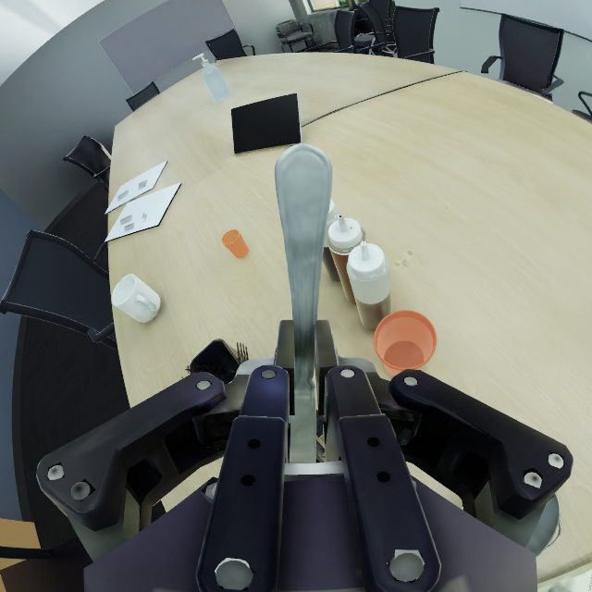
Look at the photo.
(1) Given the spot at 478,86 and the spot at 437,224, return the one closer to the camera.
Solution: the spot at 437,224
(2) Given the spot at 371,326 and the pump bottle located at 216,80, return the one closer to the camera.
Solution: the spot at 371,326
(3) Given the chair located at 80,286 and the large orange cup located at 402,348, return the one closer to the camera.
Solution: the large orange cup
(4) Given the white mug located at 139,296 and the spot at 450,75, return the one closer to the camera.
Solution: the white mug located at 139,296
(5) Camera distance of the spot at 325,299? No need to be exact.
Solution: 48 centimetres
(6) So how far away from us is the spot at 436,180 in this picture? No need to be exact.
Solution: 53 centimetres
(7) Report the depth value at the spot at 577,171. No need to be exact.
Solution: 41 centimetres
